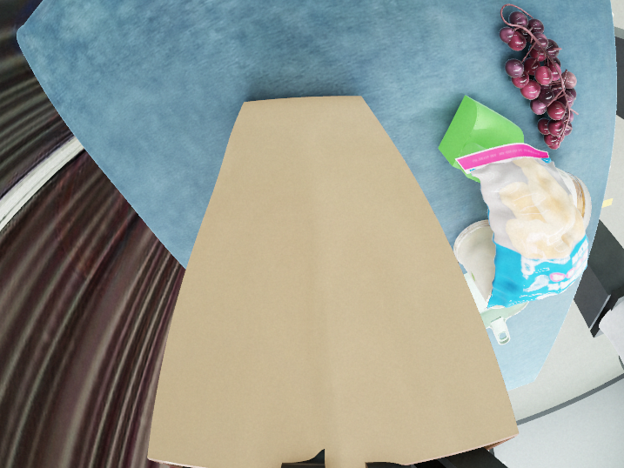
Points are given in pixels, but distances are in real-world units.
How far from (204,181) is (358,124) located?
17.4 cm

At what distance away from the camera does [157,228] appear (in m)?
0.347

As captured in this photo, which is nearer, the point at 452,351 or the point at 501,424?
the point at 501,424

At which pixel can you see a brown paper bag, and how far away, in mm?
[312,193], 160 mm

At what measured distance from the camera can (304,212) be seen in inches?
5.89

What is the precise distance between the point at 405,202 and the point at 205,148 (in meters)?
0.215

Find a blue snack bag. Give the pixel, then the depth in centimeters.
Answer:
(549, 214), 20.0 centimeters

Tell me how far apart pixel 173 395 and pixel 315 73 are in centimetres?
25.2

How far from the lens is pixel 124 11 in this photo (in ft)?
0.631

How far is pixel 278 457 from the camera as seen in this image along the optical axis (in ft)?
0.235

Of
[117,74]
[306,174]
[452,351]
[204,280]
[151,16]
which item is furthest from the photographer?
[117,74]

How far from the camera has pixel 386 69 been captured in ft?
0.792

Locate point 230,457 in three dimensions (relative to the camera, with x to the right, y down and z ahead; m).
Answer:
(-0.022, 0.061, 0.069)

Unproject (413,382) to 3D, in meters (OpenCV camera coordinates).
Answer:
(0.031, 0.044, 0.083)

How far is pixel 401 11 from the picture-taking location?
0.682 feet

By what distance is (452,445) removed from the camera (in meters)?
0.066

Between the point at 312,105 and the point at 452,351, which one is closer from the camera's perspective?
the point at 452,351

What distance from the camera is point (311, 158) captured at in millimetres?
185

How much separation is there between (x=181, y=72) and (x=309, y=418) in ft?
0.907

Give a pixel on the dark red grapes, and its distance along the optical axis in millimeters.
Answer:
(534, 28), 183 millimeters
